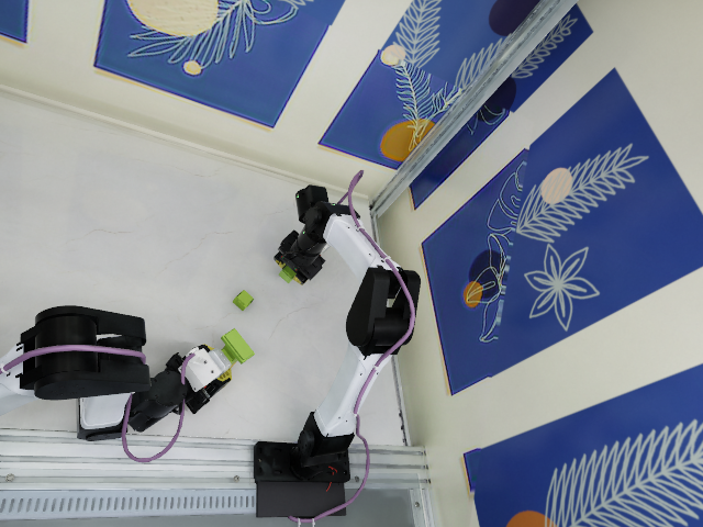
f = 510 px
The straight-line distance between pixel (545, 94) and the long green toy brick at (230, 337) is 80.8 centimeters.
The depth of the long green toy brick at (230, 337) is 95.5 centimeters.
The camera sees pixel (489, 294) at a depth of 109.0 centimeters.
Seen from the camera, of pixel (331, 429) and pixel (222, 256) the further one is pixel (222, 256).
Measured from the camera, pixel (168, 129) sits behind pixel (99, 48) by 19.5 centimeters.
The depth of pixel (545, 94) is 106.4 centimeters.
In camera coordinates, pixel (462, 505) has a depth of 103.5 centimeters.
